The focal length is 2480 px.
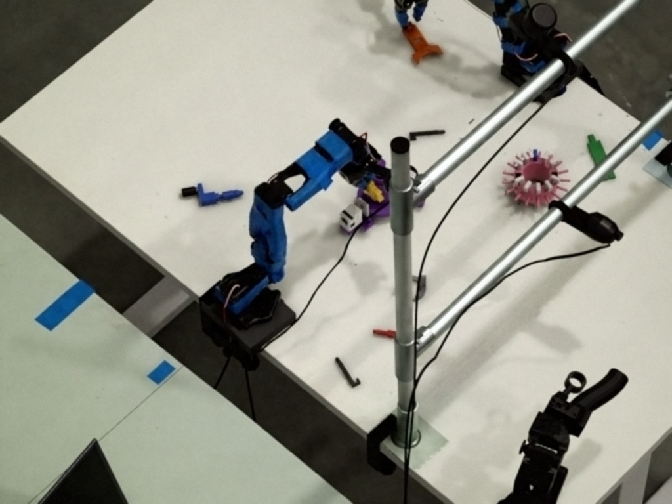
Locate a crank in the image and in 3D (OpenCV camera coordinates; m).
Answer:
(209, 201), at (-0.211, -0.085, 4.141)

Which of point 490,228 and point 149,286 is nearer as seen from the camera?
point 490,228

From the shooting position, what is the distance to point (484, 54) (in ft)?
14.168

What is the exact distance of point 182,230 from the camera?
4.126m

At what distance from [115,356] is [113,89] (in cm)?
53.9

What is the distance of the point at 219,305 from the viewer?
4016 mm

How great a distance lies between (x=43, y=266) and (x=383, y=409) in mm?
623

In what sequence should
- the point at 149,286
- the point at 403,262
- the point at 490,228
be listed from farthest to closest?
the point at 149,286
the point at 490,228
the point at 403,262

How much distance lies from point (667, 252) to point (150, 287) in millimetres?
1259

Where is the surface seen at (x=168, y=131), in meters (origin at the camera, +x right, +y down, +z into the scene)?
(-0.287, -0.206, 4.238)

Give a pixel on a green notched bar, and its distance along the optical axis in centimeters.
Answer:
(596,155), 418.7 centimeters

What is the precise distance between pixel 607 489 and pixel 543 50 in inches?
29.33

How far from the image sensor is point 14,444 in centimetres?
390.6

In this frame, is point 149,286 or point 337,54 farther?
point 149,286

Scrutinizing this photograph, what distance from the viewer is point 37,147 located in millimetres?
4224

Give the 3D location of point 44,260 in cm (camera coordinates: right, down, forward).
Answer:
(-48.3, 1.4, 409.7)

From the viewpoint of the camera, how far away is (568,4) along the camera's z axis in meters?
5.325

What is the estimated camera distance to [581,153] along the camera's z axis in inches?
165.30

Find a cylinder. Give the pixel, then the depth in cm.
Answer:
[541, 193], 410.0 cm

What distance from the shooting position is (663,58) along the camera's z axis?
524.1 cm
